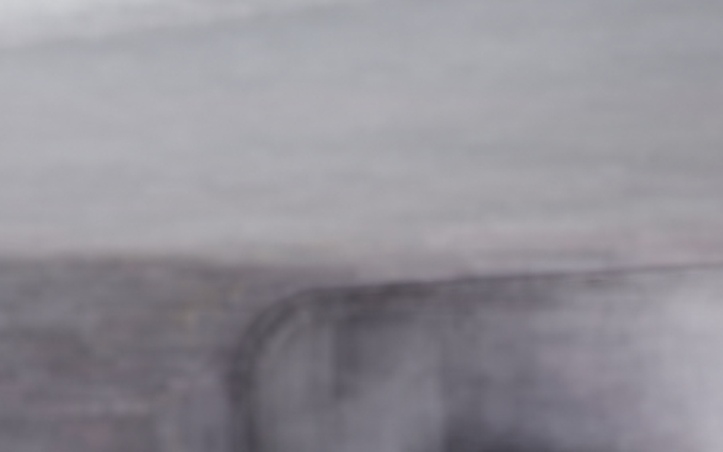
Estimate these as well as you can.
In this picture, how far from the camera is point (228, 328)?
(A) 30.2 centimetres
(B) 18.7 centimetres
(B) 18.7 centimetres
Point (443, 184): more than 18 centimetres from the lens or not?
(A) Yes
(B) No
(B) No
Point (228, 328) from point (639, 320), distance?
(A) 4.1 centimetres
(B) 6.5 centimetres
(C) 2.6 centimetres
(B) 6.5 centimetres
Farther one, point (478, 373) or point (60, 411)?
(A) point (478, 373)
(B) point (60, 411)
(A) point (478, 373)
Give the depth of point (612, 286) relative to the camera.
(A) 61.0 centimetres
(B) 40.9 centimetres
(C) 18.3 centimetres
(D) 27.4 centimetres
(C) 18.3 centimetres
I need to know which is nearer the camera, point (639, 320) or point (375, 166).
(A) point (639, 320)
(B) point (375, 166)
(B) point (375, 166)
